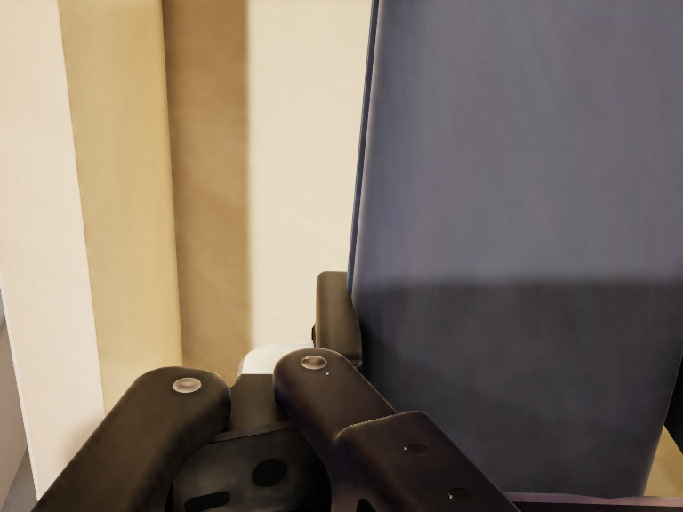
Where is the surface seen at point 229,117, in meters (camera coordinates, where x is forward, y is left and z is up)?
(0.280, 0.038, 0.047)

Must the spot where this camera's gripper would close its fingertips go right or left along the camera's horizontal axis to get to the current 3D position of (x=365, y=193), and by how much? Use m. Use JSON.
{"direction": "left", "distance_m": 0.027}

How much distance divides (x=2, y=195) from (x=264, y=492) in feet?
0.285

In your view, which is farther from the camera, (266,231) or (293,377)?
(266,231)

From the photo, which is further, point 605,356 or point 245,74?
point 245,74

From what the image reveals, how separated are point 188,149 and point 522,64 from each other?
183 millimetres

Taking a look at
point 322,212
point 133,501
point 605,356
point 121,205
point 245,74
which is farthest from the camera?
point 322,212

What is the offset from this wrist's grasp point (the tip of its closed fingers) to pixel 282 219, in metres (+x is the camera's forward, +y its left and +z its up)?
(0.127, 0.052, 0.024)

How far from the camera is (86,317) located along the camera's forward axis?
0.589ft

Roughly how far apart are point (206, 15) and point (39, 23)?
0.394 feet

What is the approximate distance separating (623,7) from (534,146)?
0.023 m

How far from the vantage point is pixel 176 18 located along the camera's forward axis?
0.264m

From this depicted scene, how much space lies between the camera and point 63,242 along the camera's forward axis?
171mm

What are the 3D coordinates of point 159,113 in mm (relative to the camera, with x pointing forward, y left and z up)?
(261, 58, 45)

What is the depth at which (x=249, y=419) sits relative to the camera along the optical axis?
0.117 meters

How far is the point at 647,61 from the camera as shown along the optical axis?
12.1 centimetres

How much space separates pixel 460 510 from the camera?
0.084m

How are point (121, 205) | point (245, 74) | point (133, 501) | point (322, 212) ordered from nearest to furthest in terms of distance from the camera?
point (133, 501), point (121, 205), point (245, 74), point (322, 212)

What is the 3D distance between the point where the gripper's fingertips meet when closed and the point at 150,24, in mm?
137

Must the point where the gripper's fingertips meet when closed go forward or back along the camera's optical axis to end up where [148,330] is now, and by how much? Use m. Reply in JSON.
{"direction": "forward", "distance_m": 0.074}

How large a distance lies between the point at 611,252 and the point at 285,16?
166mm

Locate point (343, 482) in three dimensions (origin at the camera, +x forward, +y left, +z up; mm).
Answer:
(99, 0, -27)

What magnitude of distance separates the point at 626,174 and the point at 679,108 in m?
0.012

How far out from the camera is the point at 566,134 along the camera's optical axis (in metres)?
0.125

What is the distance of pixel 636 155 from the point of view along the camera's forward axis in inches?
4.94

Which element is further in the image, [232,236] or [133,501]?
[232,236]

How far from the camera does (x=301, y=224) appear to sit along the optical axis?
0.985ft
